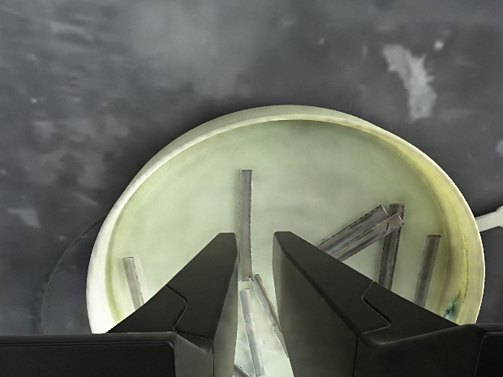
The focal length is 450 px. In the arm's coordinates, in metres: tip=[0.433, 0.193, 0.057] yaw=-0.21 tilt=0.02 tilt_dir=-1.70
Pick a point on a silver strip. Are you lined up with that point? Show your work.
Silver strip: at (242, 223)
Going straight down, the gripper lands at: (249, 222)
Offset right in the image: about -0.001 m
Offset up in the image: about 0.000 m
Image right, in the arm's axes = (cos(yaw), sin(yaw)) = (cos(-0.21), sin(-0.21)) = (0.978, -0.208)
Image up, in the arm's axes = (-sin(yaw), cos(yaw)) = (0.208, 0.978)
Move = offset right * image right + offset up * image up = -0.001 * (0.978, -0.208) + 0.000 * (0.208, 0.978) = (-0.001, 0.000) m
New position = tip + move = (0.433, 0.193) + (-0.001, 0.000) = (0.432, 0.193) m
Distance to move = sqrt((-0.001)^2 + 0.000^2) = 0.001 m
Lined up (within 0.02 m)? 0.001 < 0.02, so yes
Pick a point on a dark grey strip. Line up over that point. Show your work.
Dark grey strip: at (384, 269)
Going straight down, the gripper lands at: (249, 222)
Offset right in the image: about 0.041 m
Offset up in the image: about -0.016 m
Image right, in the arm's axes = (cos(yaw), sin(yaw)) = (cos(-0.21), sin(-0.21)) = (0.978, -0.208)
Image up, in the arm's axes = (-sin(yaw), cos(yaw)) = (0.208, 0.978)
Move = offset right * image right + offset up * image up = 0.041 * (0.978, -0.208) + (-0.016) * (0.208, 0.978) = (0.037, -0.024) m
New position = tip + move = (0.433, 0.193) + (0.037, -0.024) = (0.470, 0.169) m
Distance to move = sqrt(0.037^2 + (-0.024)^2) = 0.044 m
Lined up before moving (within 0.02 m)? 0.044 >= 0.02, so no
